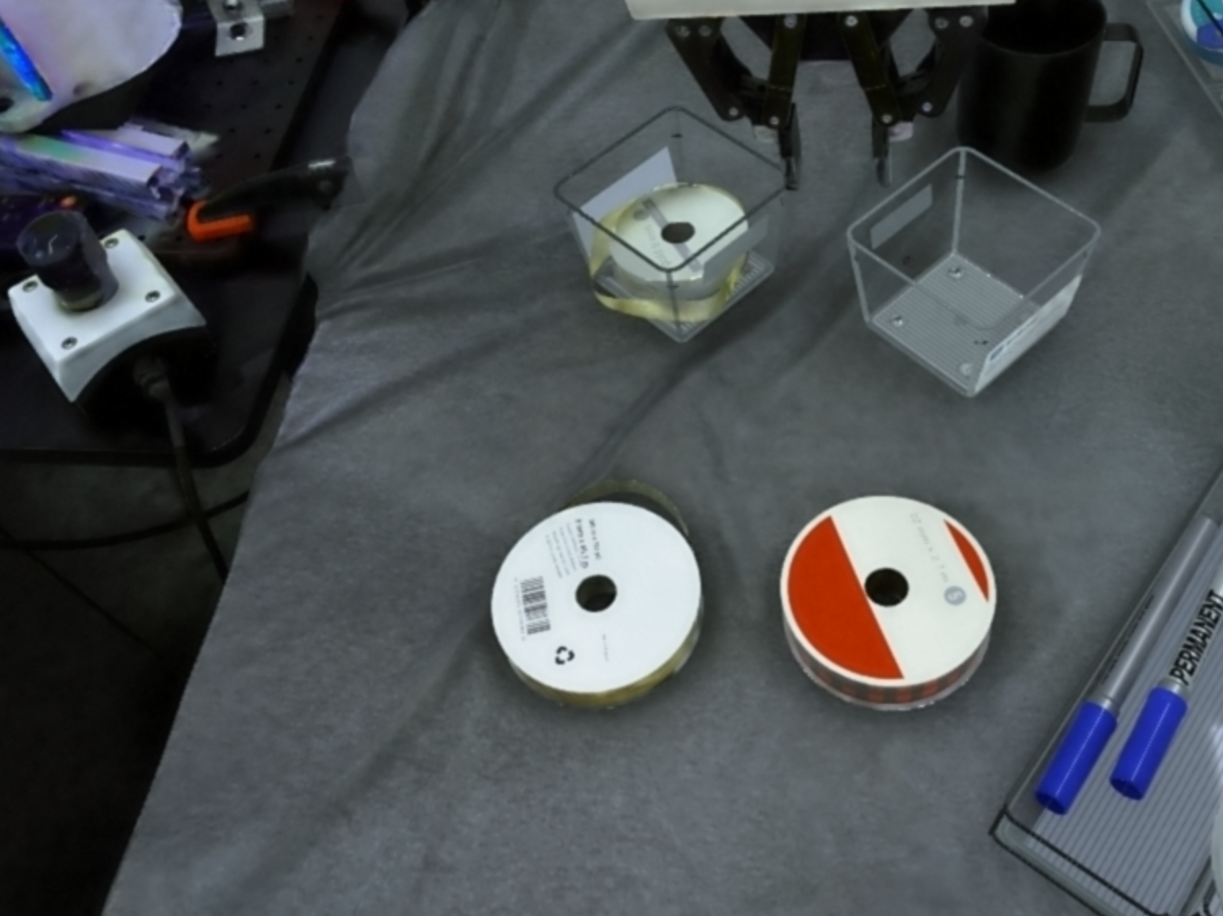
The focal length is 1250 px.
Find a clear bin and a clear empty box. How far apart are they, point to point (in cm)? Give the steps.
Clear bin: pixel (662, 142), depth ~ 74.8 cm
Clear empty box: pixel (1027, 253), depth ~ 70.6 cm
Difference across the image ~ 22.0 cm
Depth difference = 74.8 - 70.6 = 4.2 cm
Distance = sqrt(difference across the image**2 + depth difference**2) = sqrt(22.0**2 + 4.2**2) = 22.4 cm
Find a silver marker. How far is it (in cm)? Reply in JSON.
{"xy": [1132, 769], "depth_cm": 52.4}
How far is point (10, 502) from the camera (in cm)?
155.7
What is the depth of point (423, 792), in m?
0.558
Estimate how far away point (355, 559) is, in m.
0.642
